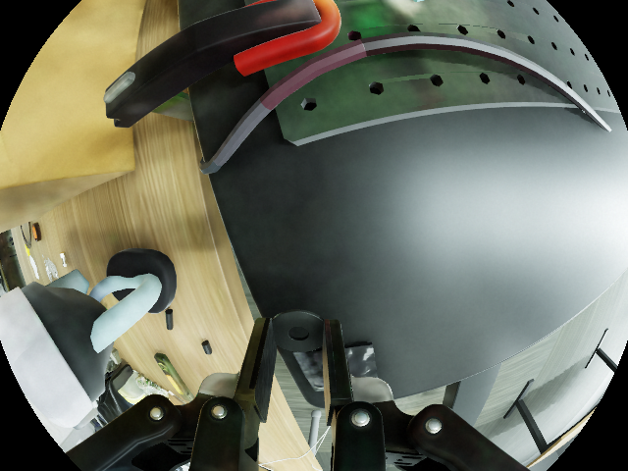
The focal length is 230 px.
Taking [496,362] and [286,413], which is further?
[286,413]

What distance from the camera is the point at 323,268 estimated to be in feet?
0.335

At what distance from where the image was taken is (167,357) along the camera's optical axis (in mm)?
260

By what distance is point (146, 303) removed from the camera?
5.88 inches

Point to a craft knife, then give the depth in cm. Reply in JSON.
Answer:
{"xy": [180, 387], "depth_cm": 26.5}

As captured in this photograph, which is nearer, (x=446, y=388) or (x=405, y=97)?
(x=405, y=97)

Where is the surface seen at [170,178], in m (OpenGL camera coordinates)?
(-0.140, 0.056, -0.186)

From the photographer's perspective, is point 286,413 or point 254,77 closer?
point 254,77

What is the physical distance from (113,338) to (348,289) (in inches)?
6.68

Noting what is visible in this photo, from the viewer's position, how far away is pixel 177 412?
0.132 feet

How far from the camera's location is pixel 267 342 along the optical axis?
0.244 ft

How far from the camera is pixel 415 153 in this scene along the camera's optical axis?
84 mm

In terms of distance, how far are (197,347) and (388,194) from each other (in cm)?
28.8

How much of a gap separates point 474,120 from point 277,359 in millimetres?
1325

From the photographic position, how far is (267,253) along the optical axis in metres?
0.103

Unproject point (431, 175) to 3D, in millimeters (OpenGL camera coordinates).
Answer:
(50, 26, -86)

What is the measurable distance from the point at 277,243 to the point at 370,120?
0.212 feet

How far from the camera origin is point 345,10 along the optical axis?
0.193 ft
